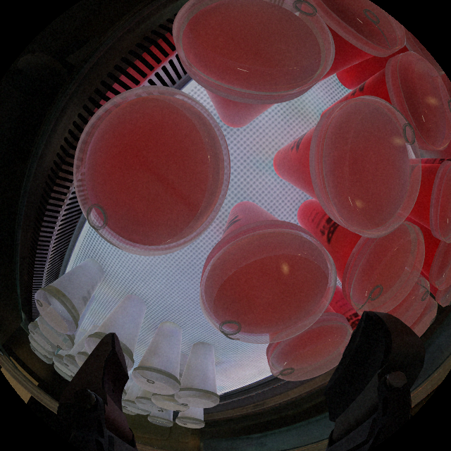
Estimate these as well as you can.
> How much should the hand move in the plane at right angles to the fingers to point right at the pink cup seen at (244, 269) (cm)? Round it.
1 to the right and 4 up
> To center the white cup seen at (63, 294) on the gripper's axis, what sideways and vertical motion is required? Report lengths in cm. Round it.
25 to the left and 6 down
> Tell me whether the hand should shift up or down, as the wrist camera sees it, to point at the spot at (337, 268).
up
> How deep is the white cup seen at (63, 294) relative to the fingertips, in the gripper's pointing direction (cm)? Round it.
10
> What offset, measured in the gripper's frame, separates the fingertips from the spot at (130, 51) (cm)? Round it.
11 to the left, 25 up and 7 forward
